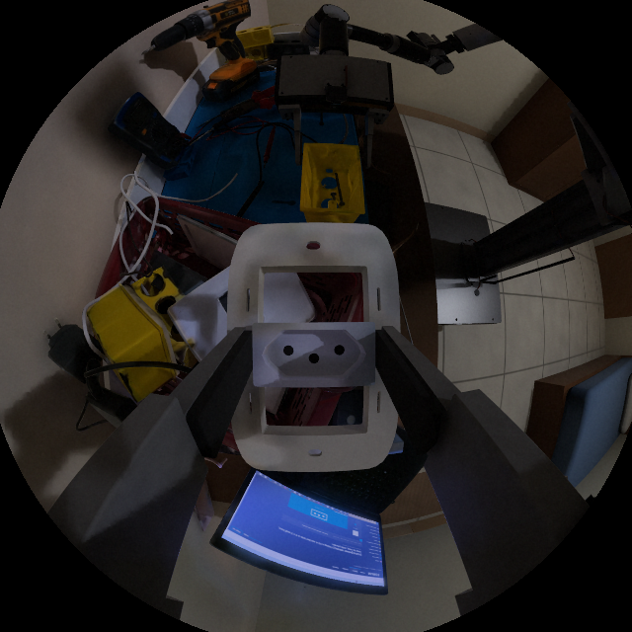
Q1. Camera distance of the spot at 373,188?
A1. Roughly 37.8 centimetres

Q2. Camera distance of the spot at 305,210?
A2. Roughly 22.5 centimetres

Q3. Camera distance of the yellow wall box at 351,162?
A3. Roughly 26.1 centimetres

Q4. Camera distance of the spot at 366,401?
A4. Roughly 8.6 centimetres

